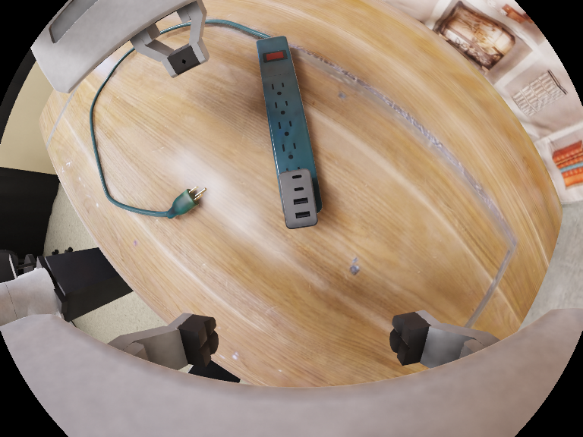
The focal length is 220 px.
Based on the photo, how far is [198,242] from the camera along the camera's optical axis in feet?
0.900

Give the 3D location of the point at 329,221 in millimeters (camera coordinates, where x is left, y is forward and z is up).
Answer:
(-47, 267, -3)

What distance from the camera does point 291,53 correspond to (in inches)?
10.37

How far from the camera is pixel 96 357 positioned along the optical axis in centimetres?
2.8

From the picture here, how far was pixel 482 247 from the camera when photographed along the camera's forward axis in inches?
10.18

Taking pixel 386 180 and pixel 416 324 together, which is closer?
pixel 416 324

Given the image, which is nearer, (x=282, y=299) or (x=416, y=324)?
(x=416, y=324)

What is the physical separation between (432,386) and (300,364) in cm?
31.2

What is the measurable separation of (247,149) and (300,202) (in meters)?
0.128

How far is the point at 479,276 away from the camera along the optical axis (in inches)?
10.22

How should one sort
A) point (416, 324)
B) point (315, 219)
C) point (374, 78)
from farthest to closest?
point (374, 78) → point (315, 219) → point (416, 324)

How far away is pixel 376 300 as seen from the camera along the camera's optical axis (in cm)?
26.7

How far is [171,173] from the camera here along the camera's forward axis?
0.274m

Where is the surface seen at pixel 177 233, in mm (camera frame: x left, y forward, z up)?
(162, 275, -21)

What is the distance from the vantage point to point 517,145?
9.80 inches

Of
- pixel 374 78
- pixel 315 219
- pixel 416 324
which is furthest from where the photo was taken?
pixel 374 78

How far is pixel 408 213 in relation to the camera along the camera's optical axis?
263 mm

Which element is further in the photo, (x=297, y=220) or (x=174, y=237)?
(x=174, y=237)

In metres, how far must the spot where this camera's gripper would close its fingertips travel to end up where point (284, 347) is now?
0.235

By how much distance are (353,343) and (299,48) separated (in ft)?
1.491

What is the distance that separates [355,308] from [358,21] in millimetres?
477

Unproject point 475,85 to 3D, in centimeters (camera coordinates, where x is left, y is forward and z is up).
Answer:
(-35.9, 25.0, 26.0)

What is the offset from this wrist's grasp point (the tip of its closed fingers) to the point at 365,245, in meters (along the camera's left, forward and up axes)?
(-0.090, 0.183, 0.015)

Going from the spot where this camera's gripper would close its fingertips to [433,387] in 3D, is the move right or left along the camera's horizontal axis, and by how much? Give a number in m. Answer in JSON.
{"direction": "right", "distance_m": 0.021}

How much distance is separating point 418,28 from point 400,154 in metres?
0.305

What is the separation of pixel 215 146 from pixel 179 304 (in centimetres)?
23.9

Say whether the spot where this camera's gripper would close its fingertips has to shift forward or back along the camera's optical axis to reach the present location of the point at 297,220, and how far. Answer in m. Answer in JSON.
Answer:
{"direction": "forward", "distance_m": 0.108}
